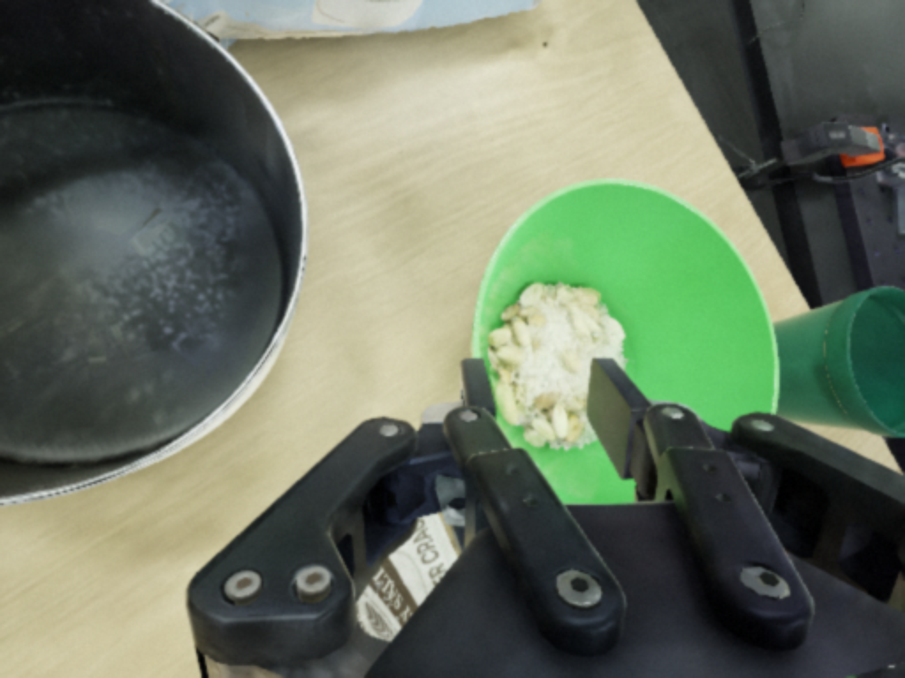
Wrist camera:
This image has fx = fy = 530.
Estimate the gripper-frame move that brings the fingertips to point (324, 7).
0.082 metres to the left; 0.130 metres up; 0.123 metres forward
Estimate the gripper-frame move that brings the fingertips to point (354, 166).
0.073 metres to the left; 0.062 metres up; 0.129 metres forward
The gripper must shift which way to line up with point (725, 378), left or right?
right
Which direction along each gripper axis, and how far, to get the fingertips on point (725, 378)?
0.115 metres to the right; 0.040 metres down; 0.089 metres forward
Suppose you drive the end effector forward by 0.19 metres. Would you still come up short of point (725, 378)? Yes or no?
no
